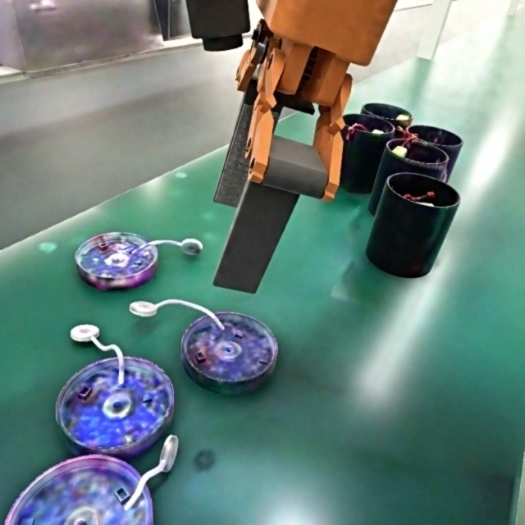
Q1. Is the width of the black cylindrical container seen at 398,237 above 10 centimetres? Yes or no?
A1. no

Q2. How long is it, the black cylindrical container seen at 398,237? Measure in cm. Digits only.
A2. 9.3

